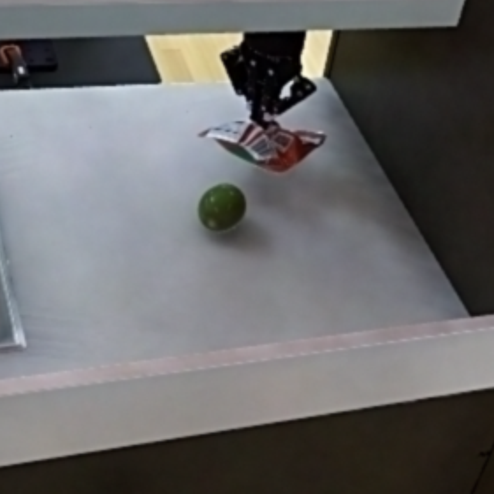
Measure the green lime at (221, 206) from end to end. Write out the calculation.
Real span ≈ 6.0 cm
Opposite edges: (221, 182), (221, 231)
Span in pixels = 231 − 182 = 49 px
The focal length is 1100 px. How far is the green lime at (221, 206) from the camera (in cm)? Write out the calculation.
Distance from the camera = focal length × real span / span in pixels = 1100 × 6.0 / 49 = 134.7 cm
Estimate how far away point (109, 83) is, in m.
1.61
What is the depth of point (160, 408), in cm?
107.7
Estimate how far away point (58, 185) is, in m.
1.37
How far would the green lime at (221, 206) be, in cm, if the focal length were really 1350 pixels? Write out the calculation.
Distance from the camera = focal length × real span / span in pixels = 1350 × 6.0 / 49 = 165.3 cm
